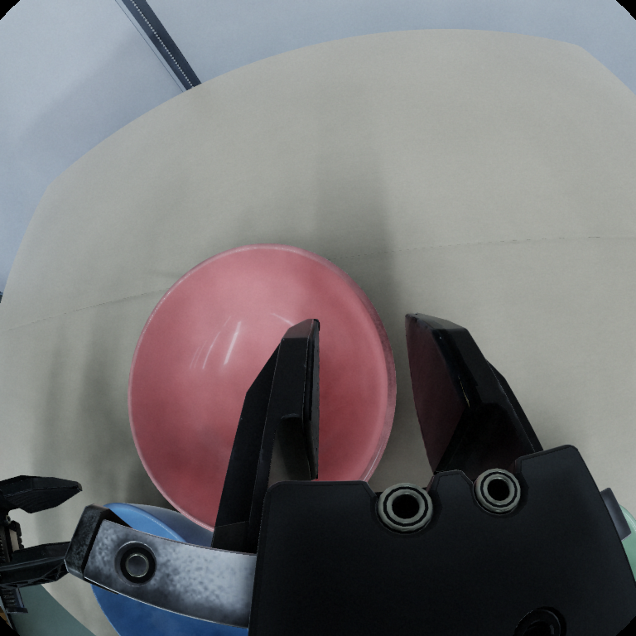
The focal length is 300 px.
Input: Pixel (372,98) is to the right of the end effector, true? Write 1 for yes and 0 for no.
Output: 1
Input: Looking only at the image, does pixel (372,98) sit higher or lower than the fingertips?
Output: Higher.
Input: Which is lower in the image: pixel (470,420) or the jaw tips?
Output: Pixel (470,420).
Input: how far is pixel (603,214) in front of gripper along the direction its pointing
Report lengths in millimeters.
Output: 81 mm.
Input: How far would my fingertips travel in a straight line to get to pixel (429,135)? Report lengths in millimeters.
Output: 201 mm.
